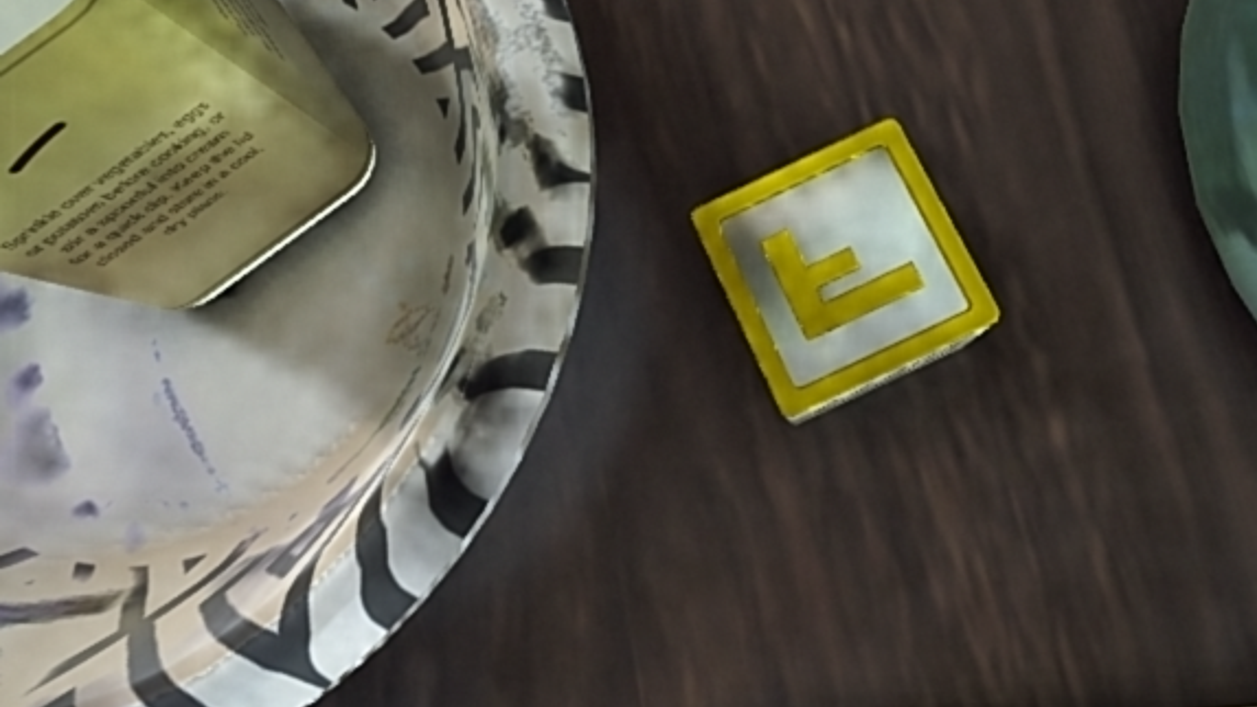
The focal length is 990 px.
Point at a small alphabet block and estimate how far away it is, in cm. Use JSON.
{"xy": [782, 247], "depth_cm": 12.6}
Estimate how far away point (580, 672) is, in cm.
14.7
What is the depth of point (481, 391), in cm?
11.6
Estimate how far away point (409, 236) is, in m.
0.162
